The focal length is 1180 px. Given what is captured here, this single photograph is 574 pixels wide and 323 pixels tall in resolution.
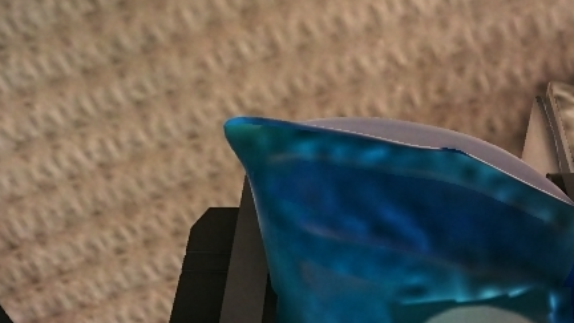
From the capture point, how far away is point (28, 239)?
0.911ft

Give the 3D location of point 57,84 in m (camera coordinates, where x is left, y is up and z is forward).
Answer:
(0.049, 0.016, 0.253)

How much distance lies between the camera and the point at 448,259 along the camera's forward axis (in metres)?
0.135

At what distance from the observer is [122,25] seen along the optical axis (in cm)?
24.4

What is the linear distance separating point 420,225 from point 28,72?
0.139 metres

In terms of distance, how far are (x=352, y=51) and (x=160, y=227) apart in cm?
6.3

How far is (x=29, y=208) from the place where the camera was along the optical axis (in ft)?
0.894

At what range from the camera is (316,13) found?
0.797ft

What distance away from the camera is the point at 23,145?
0.864 feet

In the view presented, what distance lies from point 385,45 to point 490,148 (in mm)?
93

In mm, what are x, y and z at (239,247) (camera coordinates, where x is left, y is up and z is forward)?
(6, -11, 154)

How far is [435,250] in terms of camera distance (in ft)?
0.443

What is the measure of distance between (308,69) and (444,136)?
9.7 cm

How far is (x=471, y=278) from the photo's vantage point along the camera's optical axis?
0.443 feet

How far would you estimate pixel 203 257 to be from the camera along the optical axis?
0.521ft

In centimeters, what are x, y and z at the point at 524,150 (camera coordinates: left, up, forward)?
(-5.2, 0.2, 25.5)

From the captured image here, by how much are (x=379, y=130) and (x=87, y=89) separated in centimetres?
11.6

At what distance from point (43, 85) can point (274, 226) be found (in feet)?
0.428
